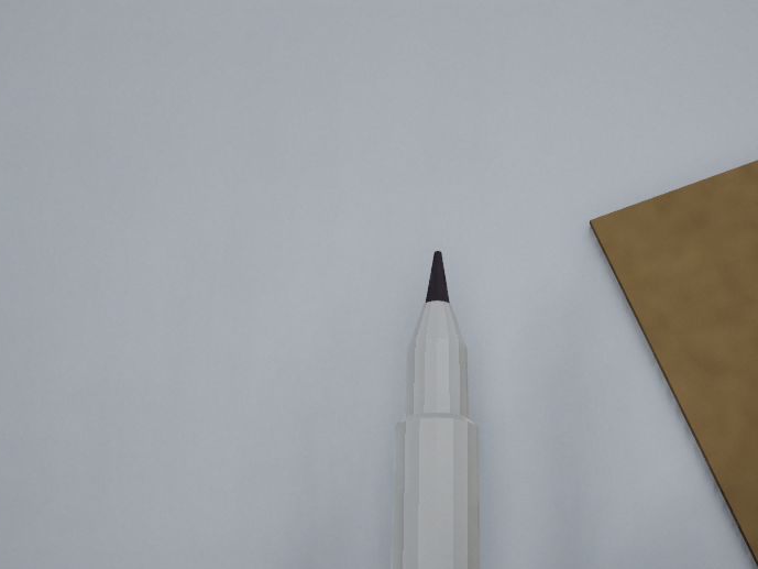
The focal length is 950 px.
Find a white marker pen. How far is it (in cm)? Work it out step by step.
Pixel: (438, 368)
Endpoints: (393, 477), (479, 477)
Apparent size = 479 − 393 = 86 px
Physical size ≈ 1.1 cm
Distance = focal length × physical size / apparent size = 950 × 1.1 / 86 = 12.2 cm
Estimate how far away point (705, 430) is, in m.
0.16
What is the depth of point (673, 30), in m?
0.19
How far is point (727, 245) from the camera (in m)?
0.17
